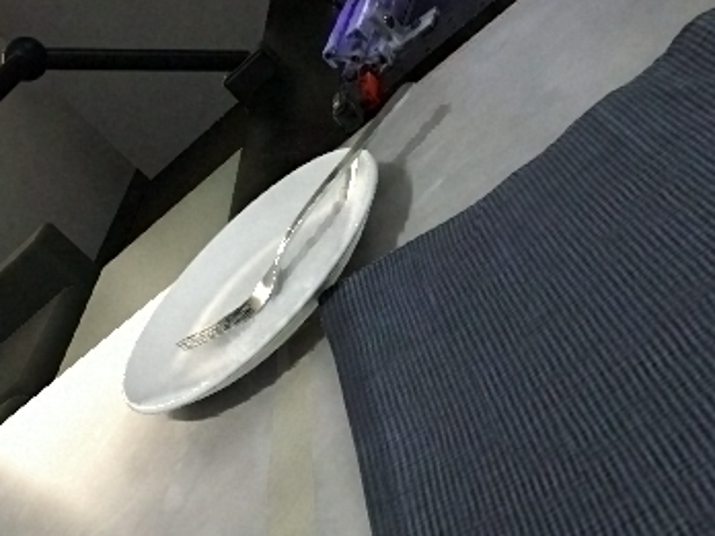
Q: Find the depth of the fork at (218, 329).
(A) 0.781 m
(B) 0.219 m
(C) 0.512 m
(D) 0.335 m
A: C
Q: Camera-to-pixel (679, 155) range?
(A) 0.107 m
(B) 0.059 m
(C) 0.355 m
(D) 0.195 m
A: C
Q: Along the viewing direction, how far away is pixel (426, 422)?
(A) 0.342 m
(B) 0.687 m
A: A
Q: Find the distance between pixel (319, 255) and the fork at (218, 329).
(A) 0.022 m
(B) 0.070 m
(C) 0.039 m
(D) 0.012 m
A: B
Q: From the camera's point of view, is pixel (668, 163) more than 0.2 m away?
(A) Yes
(B) No
A: A
Q: Order pixel (705, 249) and pixel (510, 1) by distance to the camera: which is closest?
(A) pixel (705, 249)
(B) pixel (510, 1)
A: A
Q: Please give distance of pixel (257, 284) from pixel (705, 249).
(A) 0.177 m
(B) 0.289 m
A: B
Q: Please report the distance between the lens and pixel (257, 284).
(A) 0.544 m
(B) 0.327 m
A: A
